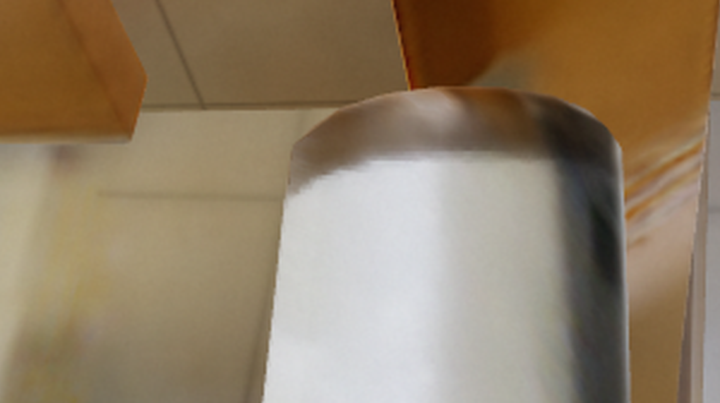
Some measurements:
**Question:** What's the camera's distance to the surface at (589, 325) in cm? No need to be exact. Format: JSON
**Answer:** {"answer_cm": 20}

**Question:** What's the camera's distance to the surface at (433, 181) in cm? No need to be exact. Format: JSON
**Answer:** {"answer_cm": 21}

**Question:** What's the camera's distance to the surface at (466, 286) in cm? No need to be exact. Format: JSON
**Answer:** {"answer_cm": 20}

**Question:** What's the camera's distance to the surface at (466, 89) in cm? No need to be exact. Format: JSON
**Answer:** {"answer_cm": 22}

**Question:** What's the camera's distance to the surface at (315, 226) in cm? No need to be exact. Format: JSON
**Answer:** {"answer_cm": 21}

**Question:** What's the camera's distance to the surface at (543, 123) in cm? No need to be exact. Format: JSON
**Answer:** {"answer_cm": 21}

